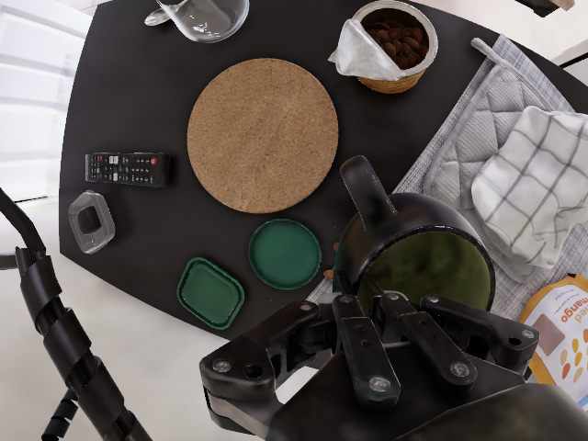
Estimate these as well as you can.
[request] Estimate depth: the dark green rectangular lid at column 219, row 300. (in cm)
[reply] 36.1
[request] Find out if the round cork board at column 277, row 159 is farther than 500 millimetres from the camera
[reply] no
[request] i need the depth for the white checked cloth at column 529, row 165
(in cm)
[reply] 21.3
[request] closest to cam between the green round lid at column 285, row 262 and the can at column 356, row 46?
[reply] can
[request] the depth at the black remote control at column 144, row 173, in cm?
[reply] 33.0
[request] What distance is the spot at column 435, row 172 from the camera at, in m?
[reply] 0.272
